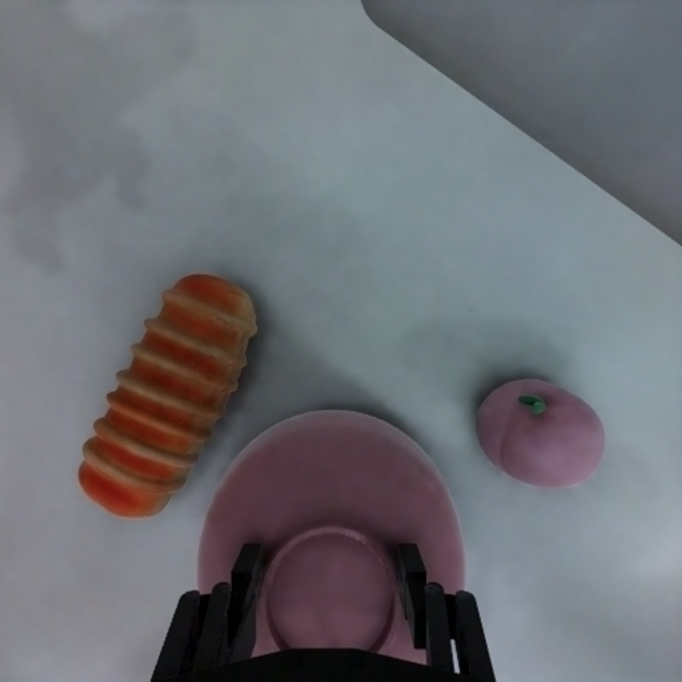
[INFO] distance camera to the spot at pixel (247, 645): 11.9 cm
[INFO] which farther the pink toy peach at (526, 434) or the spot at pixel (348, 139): The spot at pixel (348, 139)
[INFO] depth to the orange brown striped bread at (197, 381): 21.1 cm
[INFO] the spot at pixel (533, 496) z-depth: 24.0 cm
